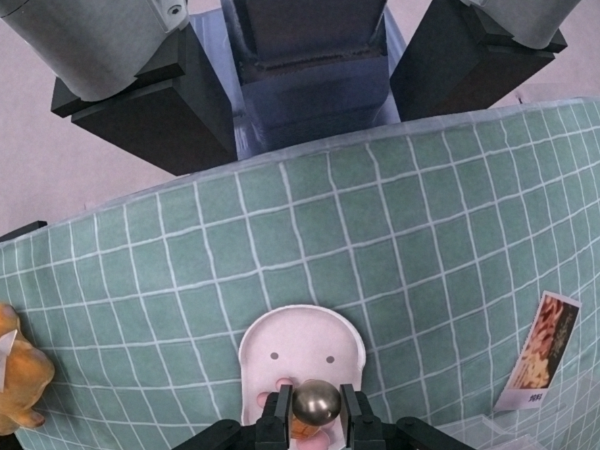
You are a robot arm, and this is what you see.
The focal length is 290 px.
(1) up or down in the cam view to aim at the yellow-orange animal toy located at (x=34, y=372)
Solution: down
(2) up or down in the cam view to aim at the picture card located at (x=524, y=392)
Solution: down
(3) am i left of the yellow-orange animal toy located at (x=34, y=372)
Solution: no
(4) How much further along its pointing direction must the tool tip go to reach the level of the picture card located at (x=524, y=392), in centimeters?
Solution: 9.4
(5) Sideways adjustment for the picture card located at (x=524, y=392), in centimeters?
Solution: 24.4 right
